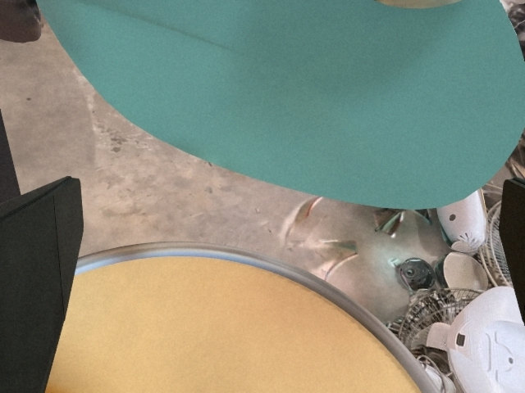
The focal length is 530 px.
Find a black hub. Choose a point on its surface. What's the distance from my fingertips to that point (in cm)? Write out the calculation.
Where the fingertips would meet: pixel (292, 241), depth ≈ 11.1 cm
Black hub: pixel (423, 277), depth ≈ 111.2 cm
Ahead = object depth - fingertip depth = 111.2 - 11.1 = 100.1 cm
Right of the fingertips ≈ 33.2 cm
Down from the fingertips ≈ 16.2 cm
Total distance = √(ahead² + right² + down²) = √(100.1² + 33.2² + 16.2²) = 106.7 cm
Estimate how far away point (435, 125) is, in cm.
24.2
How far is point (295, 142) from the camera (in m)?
0.268
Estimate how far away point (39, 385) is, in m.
0.091
